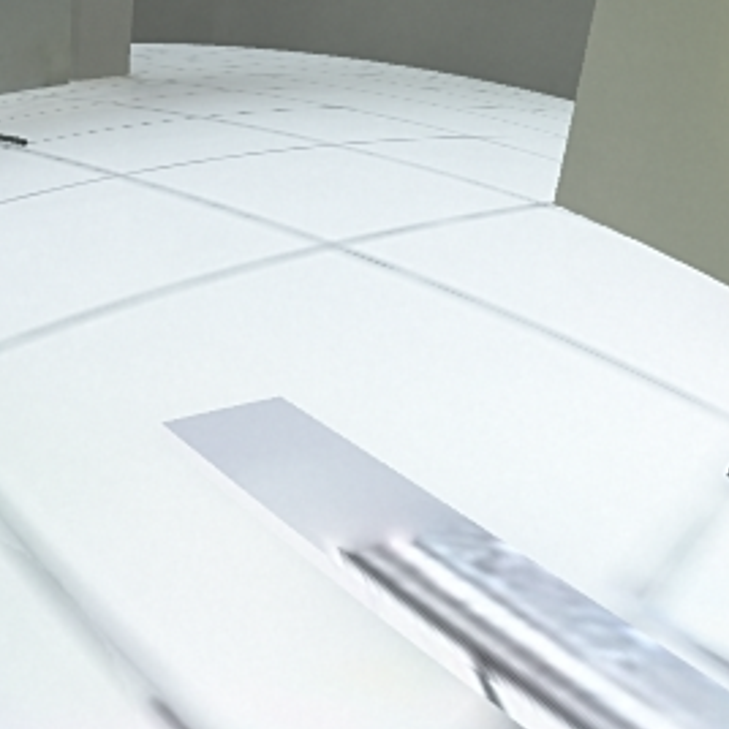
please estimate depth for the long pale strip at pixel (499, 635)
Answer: approx. 0.188 metres
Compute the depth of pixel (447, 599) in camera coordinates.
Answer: approx. 0.199 metres
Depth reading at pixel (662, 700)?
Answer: approx. 0.169 metres
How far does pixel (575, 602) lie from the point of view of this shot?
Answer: approx. 0.202 metres
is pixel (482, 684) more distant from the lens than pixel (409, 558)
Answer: no
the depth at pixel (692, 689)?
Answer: approx. 0.172 metres
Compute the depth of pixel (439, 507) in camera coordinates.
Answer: approx. 0.238 metres
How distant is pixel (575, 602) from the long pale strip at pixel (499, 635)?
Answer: approx. 0.030 metres
